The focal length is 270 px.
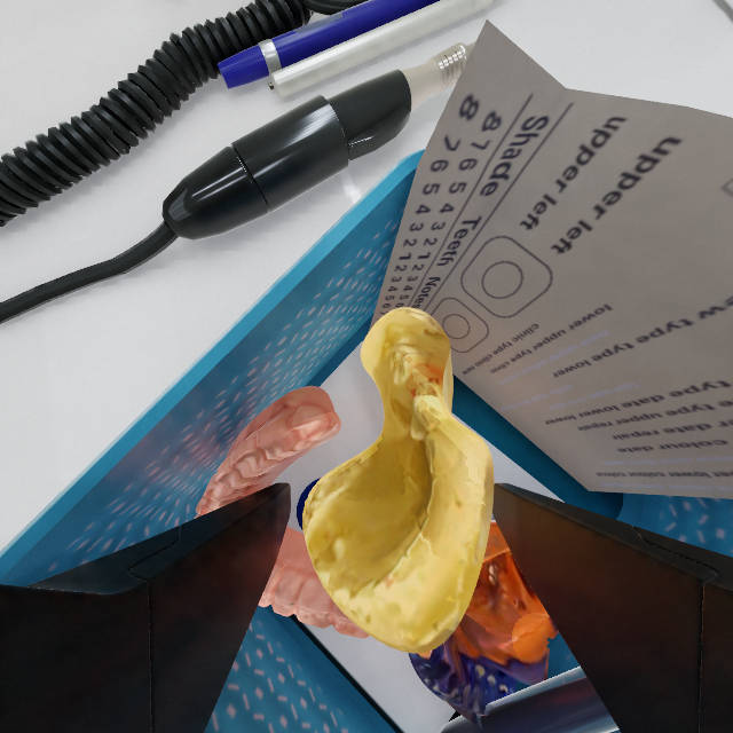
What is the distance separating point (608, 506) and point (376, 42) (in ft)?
0.80

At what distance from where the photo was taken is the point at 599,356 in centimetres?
7.0

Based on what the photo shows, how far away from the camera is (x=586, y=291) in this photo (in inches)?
2.44

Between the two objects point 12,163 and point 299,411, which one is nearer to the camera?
point 299,411

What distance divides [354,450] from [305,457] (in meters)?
0.02

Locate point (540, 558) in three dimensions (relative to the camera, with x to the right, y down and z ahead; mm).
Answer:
(41, 45, 64)

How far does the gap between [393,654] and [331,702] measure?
0.02m

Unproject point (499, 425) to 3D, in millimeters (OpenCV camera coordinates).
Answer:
(56, 25, 113)

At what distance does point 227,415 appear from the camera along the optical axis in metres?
0.07

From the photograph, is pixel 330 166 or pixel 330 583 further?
pixel 330 166

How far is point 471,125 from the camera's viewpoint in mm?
50

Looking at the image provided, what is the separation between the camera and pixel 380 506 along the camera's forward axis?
0.262 ft

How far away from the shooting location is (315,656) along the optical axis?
9.9 centimetres

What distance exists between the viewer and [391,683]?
3.82 inches

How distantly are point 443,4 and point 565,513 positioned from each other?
0.770 feet

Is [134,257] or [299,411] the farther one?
[134,257]

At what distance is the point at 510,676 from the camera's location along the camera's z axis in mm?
94
